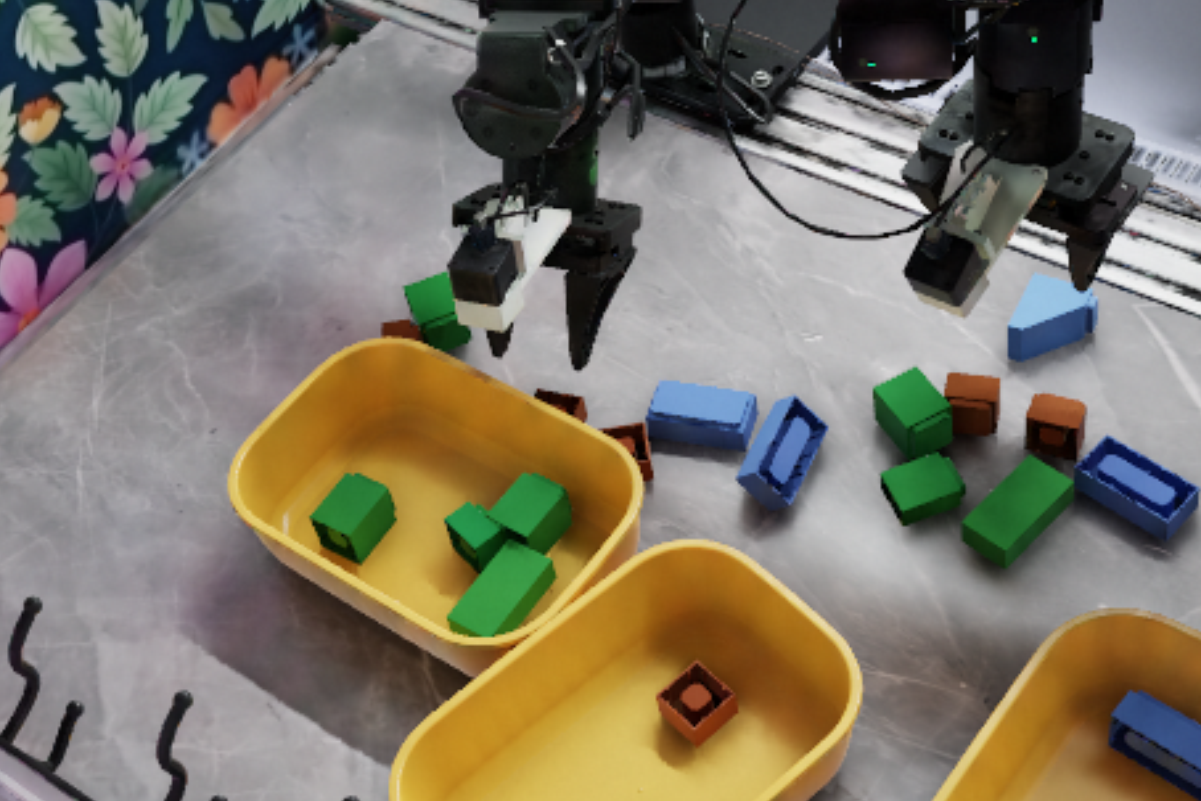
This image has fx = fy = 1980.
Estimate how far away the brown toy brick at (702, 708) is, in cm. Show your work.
Actual size: about 3.7 cm
Opposite edges: (673, 679), (720, 726)
Apparent size = sqrt((720 - 673)^2 + (726 - 679)^2) = 66 px
Distance = focal length * actual size / apparent size = 1980 * 3.7 / 66 = 111.0 cm
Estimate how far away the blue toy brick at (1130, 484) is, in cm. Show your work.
Actual size: about 6.9 cm
Opposite edges: (1084, 457), (1188, 518)
Apparent size = sqrt((1188 - 1084)^2 + (518 - 457)^2) = 121 px
Distance = focal length * actual size / apparent size = 1980 * 6.9 / 121 = 112.9 cm
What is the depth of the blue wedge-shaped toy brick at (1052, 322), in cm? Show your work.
Actual size: about 4.8 cm
Opposite edges: (1043, 353), (1066, 281)
Apparent size = sqrt((1066 - 1043)^2 + (353 - 281)^2) = 76 px
Distance = focal length * actual size / apparent size = 1980 * 4.8 / 76 = 125.1 cm
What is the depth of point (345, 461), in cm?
128.2
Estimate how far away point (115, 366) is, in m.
1.375
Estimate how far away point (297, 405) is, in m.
1.243
